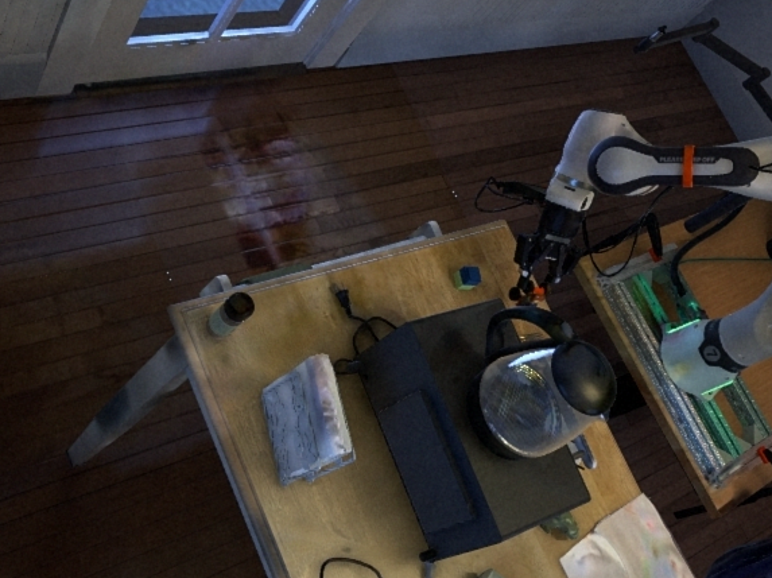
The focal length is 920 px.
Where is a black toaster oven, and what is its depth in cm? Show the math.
Location: (418, 438)
Endpoints: (432, 315), (517, 534)
Apparent size = √((517 - 432)² + (534 - 315)²) = 235 px
Actual size ≈ 35.5 cm
Distance from the camera = focal length · actual size / apparent size = 920 · 35.5 / 235 = 139.0 cm
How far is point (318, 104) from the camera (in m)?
3.095
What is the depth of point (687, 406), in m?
1.973
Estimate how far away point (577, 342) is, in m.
1.310
